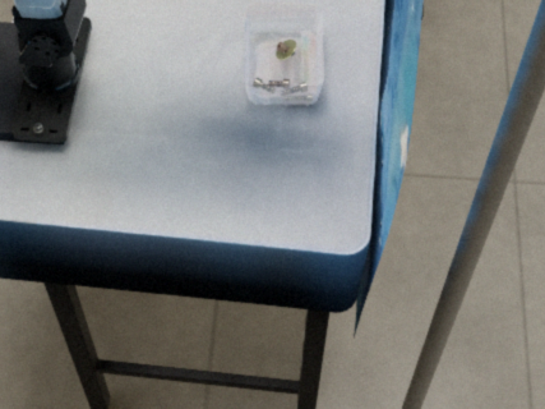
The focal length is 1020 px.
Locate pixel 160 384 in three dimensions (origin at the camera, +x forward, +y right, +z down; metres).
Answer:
(1.897, -0.209, 0.334)

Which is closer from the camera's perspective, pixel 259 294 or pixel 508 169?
pixel 508 169

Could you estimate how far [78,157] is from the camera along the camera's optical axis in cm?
126.9

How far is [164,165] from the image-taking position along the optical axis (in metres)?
1.26

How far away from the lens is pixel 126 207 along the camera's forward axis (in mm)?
1231

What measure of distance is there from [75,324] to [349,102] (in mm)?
555

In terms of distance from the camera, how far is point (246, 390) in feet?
6.21

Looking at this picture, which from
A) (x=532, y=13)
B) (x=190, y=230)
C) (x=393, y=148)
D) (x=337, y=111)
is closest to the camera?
(x=393, y=148)

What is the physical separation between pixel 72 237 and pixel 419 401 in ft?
1.60

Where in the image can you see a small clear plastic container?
(286, 26)

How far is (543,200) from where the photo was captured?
2127 mm

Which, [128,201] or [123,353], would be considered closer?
[128,201]

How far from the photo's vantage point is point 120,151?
1275 millimetres

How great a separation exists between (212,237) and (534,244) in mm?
1050

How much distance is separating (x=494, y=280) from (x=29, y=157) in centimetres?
108.2

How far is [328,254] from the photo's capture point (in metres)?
1.21

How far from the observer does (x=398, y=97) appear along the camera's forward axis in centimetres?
101.8

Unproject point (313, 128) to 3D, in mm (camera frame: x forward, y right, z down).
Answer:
(1299, 52, -97)
